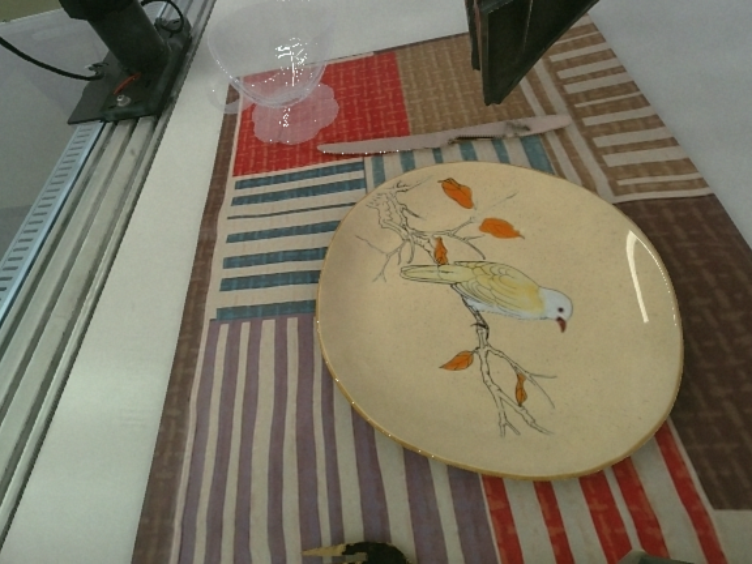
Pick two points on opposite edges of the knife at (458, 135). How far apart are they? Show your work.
True size ≈ 20.4 cm
Edge pixels: (333, 152), (571, 121)
Apparent size = √((571 - 333)² + (152 - 121)²) = 240 px
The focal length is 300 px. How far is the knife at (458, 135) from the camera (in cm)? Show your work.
Depth = focal length · true size / apparent size = 300 · 20.4 / 240 = 25.5 cm
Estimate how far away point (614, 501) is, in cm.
15.3
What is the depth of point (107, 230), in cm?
30.2
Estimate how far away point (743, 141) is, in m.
0.23
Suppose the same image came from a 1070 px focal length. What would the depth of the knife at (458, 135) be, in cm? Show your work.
Depth = focal length · true size / apparent size = 1070 · 20.4 / 240 = 91.0 cm
